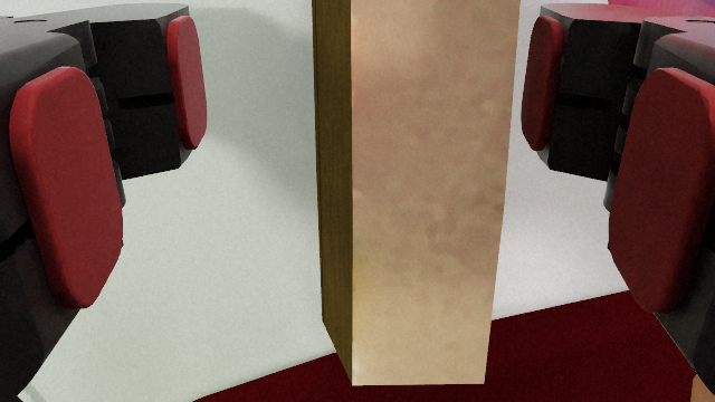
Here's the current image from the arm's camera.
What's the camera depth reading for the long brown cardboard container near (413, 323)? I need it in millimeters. 170 mm
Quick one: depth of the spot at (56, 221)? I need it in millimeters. 70 mm
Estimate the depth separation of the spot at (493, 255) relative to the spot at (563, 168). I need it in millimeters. 27 mm
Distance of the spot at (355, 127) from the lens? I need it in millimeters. 153 mm
